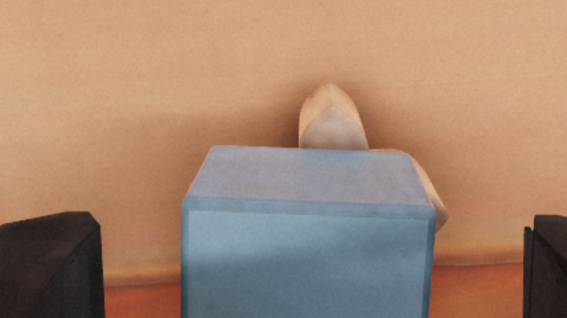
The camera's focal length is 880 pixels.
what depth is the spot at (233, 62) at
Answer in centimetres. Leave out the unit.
14.9
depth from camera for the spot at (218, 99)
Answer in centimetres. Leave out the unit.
15.0
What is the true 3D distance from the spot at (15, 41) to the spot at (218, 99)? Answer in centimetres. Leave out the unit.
3.6
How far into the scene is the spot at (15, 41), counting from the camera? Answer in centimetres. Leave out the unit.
14.9
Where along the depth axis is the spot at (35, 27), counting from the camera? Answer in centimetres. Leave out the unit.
14.8
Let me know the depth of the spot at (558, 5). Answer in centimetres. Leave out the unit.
14.5
